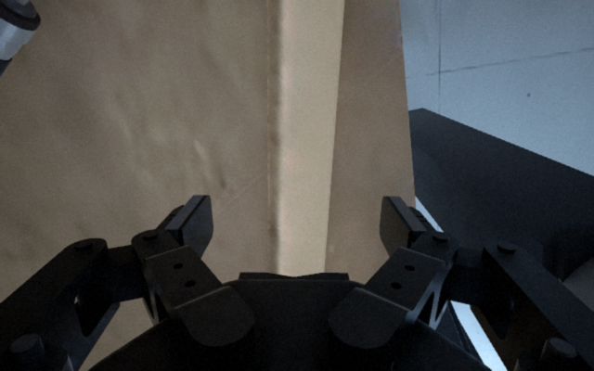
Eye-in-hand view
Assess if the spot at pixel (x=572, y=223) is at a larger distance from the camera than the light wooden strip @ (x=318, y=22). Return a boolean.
true
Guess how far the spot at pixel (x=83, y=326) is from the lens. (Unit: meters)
Its depth is about 0.095 m.
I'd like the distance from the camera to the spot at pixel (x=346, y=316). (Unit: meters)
Roughly 0.062 m.
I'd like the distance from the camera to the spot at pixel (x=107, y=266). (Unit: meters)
That's 0.099 m.
